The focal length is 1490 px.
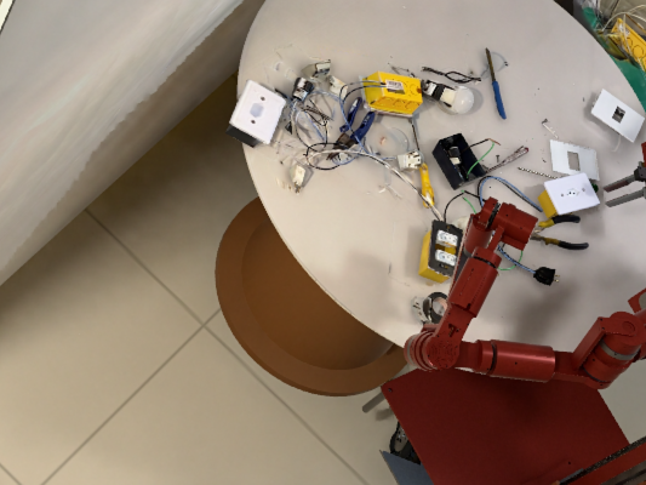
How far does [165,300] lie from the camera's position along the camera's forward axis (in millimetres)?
3633

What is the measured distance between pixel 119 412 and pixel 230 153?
807 millimetres

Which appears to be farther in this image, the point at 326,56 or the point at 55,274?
the point at 55,274

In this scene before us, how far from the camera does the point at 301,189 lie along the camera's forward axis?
297.6 centimetres

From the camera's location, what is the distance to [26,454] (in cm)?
331.8

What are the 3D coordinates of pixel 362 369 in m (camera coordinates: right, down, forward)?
(0.101, 0.319, 3.748)

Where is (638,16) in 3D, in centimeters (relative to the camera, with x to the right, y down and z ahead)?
(81.7, -58.6, 386.3)

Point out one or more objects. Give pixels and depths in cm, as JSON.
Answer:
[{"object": "white wall socket", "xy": [552, 200], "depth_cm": 316.9}, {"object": "black open junction box", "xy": [461, 178], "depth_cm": 309.5}, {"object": "white cover plate", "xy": [605, 112], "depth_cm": 338.5}, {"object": "upturned yellow box", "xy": [402, 91], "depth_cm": 310.9}]

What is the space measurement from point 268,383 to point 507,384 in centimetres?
58.3

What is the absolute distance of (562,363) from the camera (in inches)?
106.13

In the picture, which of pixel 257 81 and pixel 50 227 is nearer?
pixel 257 81

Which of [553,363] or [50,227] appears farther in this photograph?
[50,227]

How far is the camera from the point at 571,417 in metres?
3.660

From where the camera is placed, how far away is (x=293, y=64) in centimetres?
310.7

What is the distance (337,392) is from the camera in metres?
3.692

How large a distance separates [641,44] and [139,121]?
138.6 centimetres

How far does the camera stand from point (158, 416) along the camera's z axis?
3.491 metres

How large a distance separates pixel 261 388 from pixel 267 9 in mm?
984
